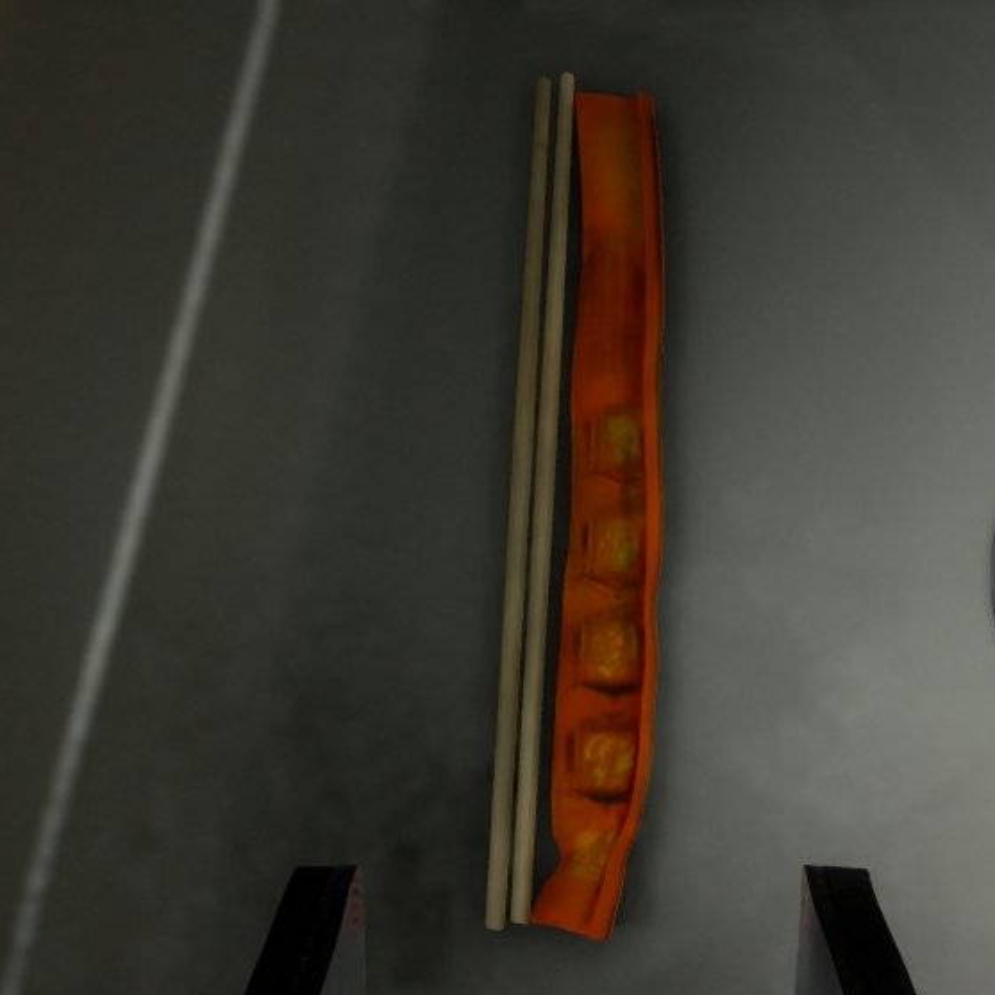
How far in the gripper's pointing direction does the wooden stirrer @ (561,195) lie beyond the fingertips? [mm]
about 262 millimeters

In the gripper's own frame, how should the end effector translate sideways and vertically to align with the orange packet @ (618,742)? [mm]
right: 9 millimeters, down: 71 millimeters

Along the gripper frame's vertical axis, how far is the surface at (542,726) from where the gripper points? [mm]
down: 69 millimeters

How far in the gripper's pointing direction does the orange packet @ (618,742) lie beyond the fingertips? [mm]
about 202 millimeters

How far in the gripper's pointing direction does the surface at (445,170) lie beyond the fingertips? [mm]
about 269 millimeters

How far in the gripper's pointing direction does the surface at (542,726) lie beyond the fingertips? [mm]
about 207 millimeters

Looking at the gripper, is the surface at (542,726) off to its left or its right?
left

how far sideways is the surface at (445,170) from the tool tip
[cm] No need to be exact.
left: 4 centimeters

